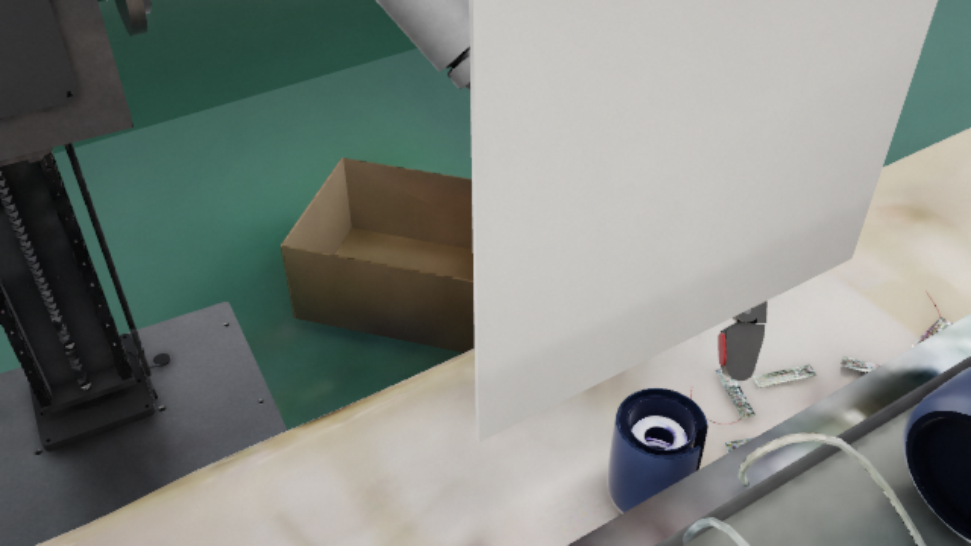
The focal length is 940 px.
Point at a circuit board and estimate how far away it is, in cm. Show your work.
Pixel: (782, 373)
Endpoints: (755, 382), (813, 370)
Apparent size = sqrt((813 - 755)^2 + (382 - 370)^2) = 59 px
Physical size ≈ 7.2 cm
Depth = focal length * physical size / apparent size = 940 * 7.2 / 59 = 114.7 cm
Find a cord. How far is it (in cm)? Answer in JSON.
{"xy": [783, 442], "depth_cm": 44.1}
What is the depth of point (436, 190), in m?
2.323
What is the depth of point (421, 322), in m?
2.118
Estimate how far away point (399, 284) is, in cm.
205.9
